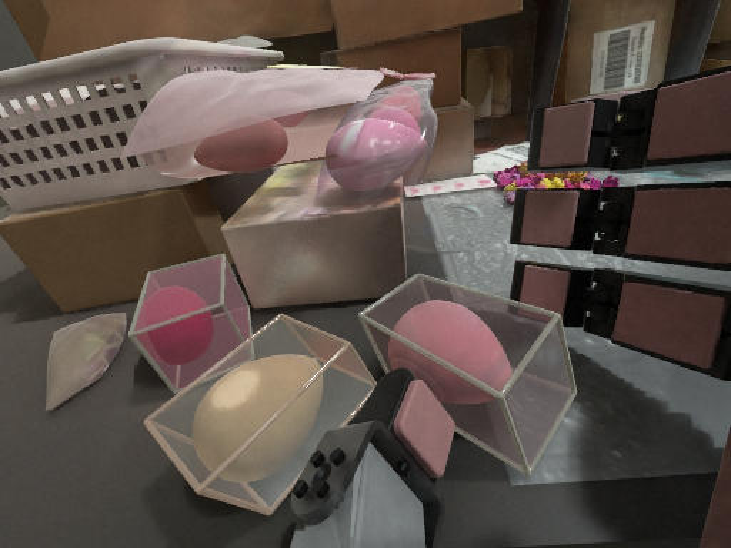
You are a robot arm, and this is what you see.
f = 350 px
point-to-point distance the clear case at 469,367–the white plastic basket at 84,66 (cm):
25.9
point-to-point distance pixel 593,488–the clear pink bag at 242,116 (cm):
21.7
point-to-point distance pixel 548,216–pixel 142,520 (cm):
21.0
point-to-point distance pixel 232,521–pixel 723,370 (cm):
17.8
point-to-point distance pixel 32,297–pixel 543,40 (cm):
58.8
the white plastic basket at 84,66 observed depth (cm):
19.9
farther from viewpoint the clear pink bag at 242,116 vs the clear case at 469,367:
clear pink bag
